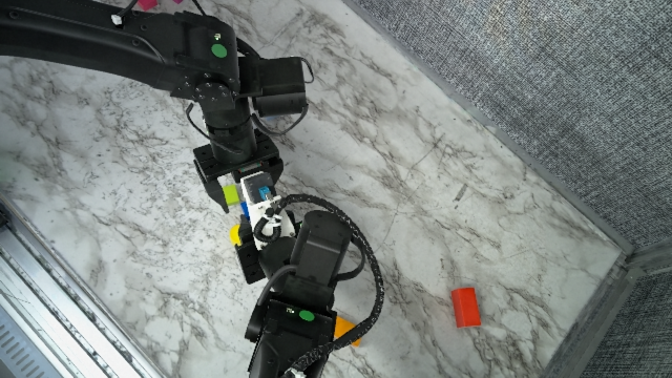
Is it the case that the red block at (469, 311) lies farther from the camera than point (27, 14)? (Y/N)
Y.
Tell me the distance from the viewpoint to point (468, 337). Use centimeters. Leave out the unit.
75.2
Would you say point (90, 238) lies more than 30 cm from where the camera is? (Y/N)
Y.
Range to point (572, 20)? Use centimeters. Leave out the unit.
70.8
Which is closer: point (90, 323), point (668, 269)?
point (90, 323)
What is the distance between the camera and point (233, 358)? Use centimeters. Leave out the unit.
67.8
